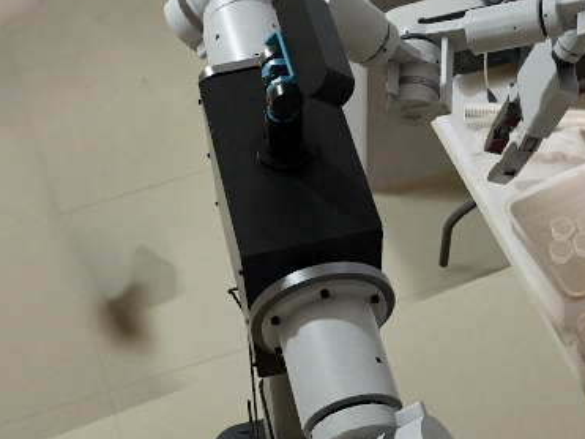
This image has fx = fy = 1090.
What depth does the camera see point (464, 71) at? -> 2.28 metres
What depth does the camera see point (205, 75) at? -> 1.42 metres
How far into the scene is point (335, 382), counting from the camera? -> 1.17 metres
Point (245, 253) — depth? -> 1.22 metres
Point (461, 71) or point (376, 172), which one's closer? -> point (461, 71)
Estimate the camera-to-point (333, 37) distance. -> 1.18 metres
